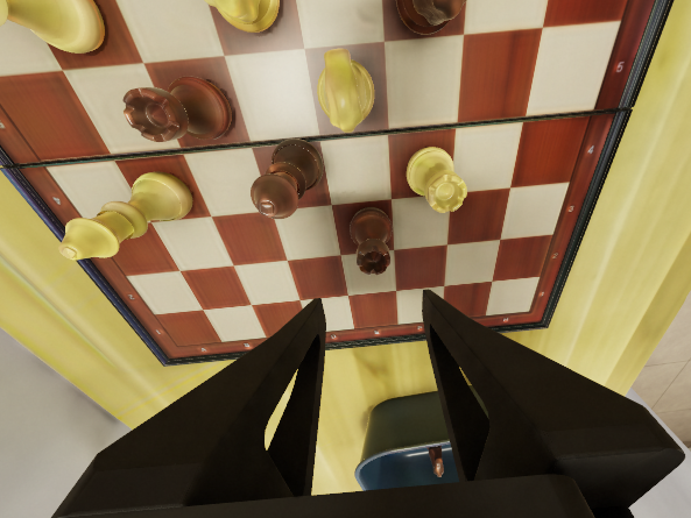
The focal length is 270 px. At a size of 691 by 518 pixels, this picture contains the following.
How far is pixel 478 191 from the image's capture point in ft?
0.496

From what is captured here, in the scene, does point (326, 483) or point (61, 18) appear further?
point (326, 483)

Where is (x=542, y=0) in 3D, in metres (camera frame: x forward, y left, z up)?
(0.107, -0.085, 0.110)

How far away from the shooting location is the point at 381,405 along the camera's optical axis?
0.304 meters

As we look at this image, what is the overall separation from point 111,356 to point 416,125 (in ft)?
1.084

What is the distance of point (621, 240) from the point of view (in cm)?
18.8

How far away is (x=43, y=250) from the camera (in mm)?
223

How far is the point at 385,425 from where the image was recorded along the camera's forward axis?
0.923 feet

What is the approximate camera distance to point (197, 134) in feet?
0.445

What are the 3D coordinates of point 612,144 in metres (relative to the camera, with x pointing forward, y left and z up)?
(0.132, -0.148, 0.063)

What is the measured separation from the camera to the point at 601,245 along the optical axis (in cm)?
19.1

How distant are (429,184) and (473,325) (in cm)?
6.6

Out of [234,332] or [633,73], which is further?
[234,332]

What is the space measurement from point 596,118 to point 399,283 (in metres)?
0.143

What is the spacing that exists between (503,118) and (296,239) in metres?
0.133

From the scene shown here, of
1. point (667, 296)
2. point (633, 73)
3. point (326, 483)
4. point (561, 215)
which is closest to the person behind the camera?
point (633, 73)

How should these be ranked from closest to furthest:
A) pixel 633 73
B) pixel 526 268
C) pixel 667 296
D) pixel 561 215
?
1. pixel 633 73
2. pixel 561 215
3. pixel 526 268
4. pixel 667 296

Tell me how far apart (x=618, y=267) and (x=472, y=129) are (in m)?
0.192

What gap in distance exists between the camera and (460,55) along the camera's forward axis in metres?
0.119

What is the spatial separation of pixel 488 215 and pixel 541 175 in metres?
0.035

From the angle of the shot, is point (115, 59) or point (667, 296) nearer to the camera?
point (115, 59)

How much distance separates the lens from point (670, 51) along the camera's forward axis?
0.423ft

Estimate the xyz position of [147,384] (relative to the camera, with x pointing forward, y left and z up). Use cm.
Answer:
(30.6, 19.5, -12.8)
